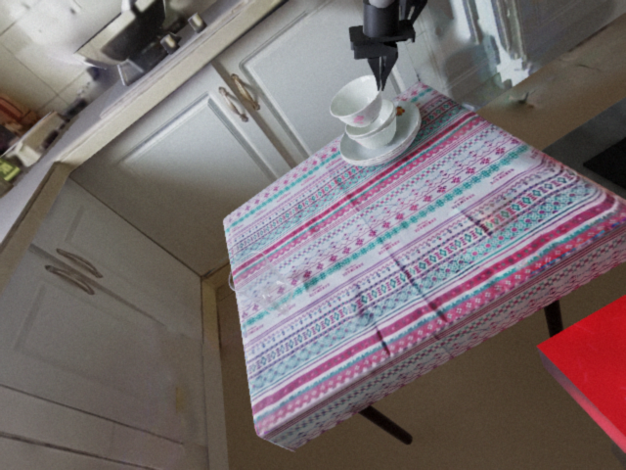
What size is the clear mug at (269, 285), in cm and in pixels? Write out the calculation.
Actual size ≈ 11.6 cm
Edge pixels: (235, 264), (291, 298)
Apparent size = √((291 − 235)² + (298 − 264)²) = 66 px
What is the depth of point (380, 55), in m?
0.595
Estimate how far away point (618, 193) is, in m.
0.836
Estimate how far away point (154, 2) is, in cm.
111.6
